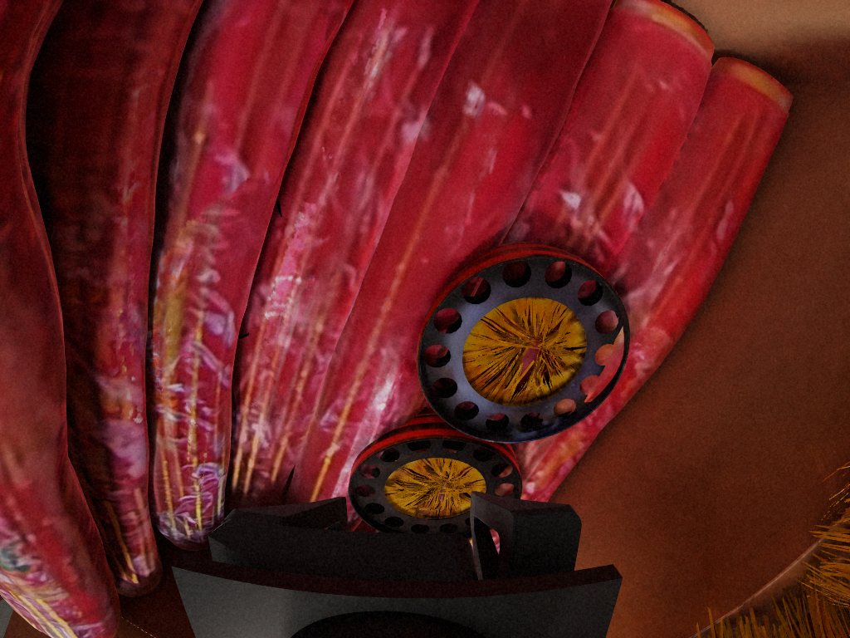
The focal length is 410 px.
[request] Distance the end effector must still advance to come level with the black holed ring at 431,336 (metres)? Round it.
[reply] about 0.13 metres
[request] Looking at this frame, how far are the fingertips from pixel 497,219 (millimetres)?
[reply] about 187 millimetres
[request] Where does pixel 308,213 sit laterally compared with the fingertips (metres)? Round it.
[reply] left by 0.07 metres
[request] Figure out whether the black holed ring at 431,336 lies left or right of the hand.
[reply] right
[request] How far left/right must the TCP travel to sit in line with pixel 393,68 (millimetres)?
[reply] left by 11 millimetres
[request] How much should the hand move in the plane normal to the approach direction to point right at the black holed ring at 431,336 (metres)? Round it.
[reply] right by 0.01 metres, then up by 0.07 metres
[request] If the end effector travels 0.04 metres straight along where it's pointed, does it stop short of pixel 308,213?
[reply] yes
